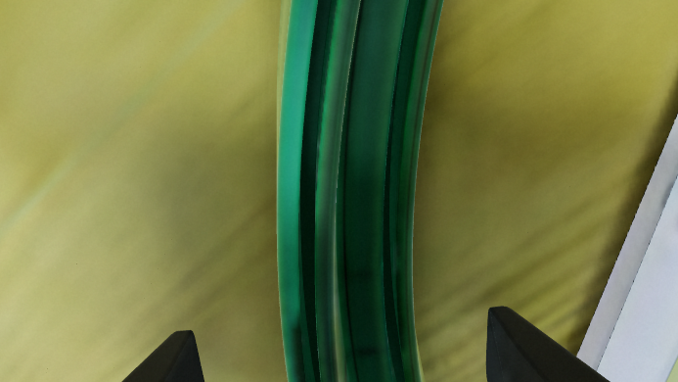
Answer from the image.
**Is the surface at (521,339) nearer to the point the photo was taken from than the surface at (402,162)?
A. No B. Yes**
B

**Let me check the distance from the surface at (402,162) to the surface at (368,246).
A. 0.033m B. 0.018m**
B

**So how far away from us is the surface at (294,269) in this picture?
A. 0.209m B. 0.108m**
B

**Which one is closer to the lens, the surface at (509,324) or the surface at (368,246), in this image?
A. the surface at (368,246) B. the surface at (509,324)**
B

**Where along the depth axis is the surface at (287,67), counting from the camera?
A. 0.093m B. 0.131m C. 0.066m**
A

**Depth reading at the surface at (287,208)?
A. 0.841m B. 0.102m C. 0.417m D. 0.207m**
B

